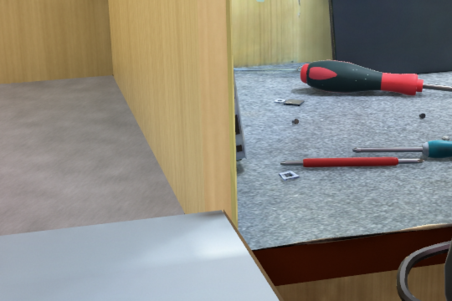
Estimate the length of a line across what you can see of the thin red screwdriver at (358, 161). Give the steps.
True span ≈ 10.3 cm
Endpoints: (280, 163), (424, 160)
Span in pixels = √((424 - 280)² + (163 - 160)²) = 144 px
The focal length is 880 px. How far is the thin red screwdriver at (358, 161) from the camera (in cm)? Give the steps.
Distance = focal length · true span / span in pixels = 880 · 10.3 / 144 = 62.9 cm
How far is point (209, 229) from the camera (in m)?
0.460
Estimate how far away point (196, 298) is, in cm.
38.7
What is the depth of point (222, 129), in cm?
47.3
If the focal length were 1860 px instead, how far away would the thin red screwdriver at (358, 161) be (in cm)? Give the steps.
Distance = focal length · true span / span in pixels = 1860 · 10.3 / 144 = 133.0 cm
